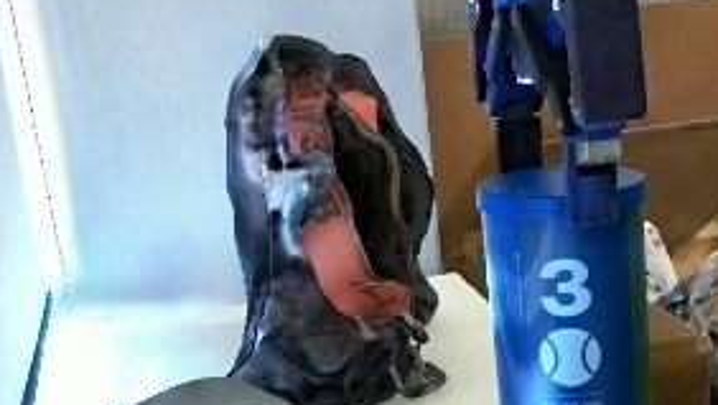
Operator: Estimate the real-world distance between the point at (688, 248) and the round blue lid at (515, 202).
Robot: 1.35 meters
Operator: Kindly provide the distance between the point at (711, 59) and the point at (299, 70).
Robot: 1.12 meters
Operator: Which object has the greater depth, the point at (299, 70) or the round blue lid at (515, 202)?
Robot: The point at (299, 70)
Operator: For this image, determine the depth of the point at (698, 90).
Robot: 1.87 meters
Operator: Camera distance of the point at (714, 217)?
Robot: 1.77 meters
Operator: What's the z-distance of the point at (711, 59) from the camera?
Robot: 1.87 meters
